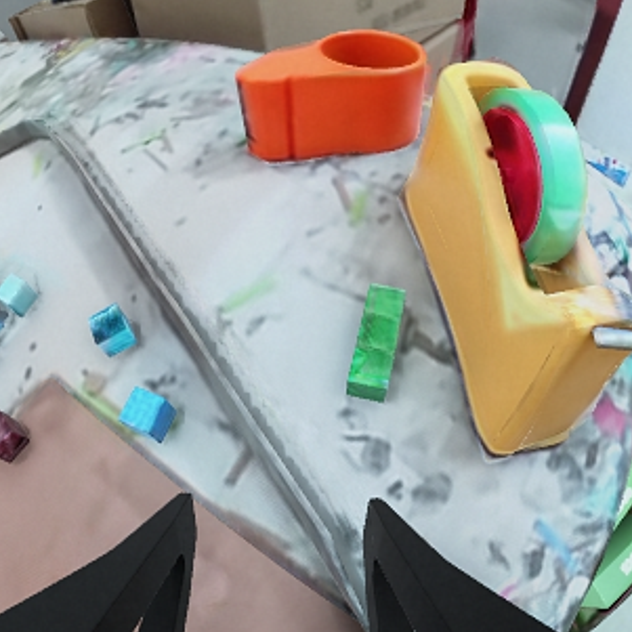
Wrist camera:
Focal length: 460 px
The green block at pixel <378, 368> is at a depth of twenty-two centimetres.
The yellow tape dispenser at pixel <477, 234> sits twenty-one centimetres from the camera.
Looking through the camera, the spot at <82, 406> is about twenty-four centimetres away.
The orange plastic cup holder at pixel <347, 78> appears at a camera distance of twenty-nine centimetres.
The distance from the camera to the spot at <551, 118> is seventeen centimetres.
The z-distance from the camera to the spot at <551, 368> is sixteen centimetres.
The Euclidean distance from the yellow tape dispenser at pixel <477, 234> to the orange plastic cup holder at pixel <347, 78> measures fifteen centimetres.
